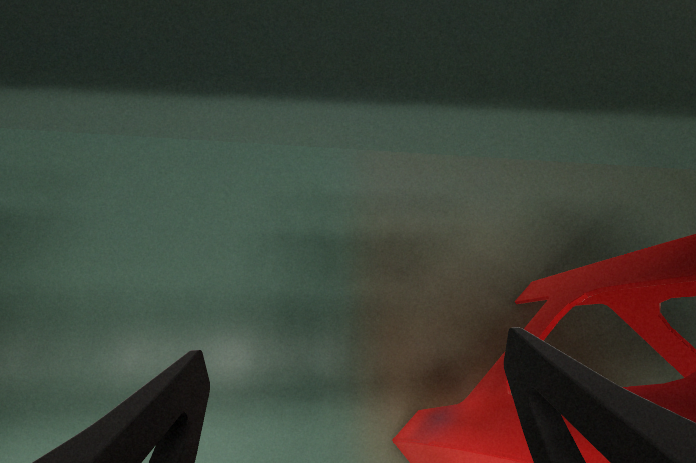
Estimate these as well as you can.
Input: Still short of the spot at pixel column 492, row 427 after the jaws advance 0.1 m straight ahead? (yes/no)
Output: Yes.
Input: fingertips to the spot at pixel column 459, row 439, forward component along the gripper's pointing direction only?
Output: About 20.2 cm.
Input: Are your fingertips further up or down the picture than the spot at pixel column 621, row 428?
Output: In the picture, the fingertips appear further up.
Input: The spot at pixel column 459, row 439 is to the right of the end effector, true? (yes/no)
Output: Yes.
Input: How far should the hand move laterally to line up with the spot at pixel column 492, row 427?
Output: 14.2 cm to the right, more or less.
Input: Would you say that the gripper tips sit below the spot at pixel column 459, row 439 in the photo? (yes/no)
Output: No.
